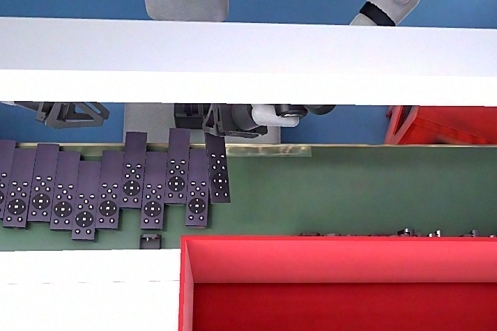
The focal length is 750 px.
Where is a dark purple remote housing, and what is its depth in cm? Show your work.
Location: (157, 200)
Edge pixels: (151, 231), (157, 151)
Apparent span = sqrt((157 - 151)^2 + (231 - 151)^2) = 80 px
Physical span: about 17.0 cm
Depth = focal length * physical span / apparent span = 750 * 17.0 / 80 = 159.4 cm
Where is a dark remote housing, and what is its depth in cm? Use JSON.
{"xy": [216, 185], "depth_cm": 142.1}
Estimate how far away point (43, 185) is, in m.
1.482
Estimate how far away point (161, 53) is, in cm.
50.7
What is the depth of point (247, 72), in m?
0.510
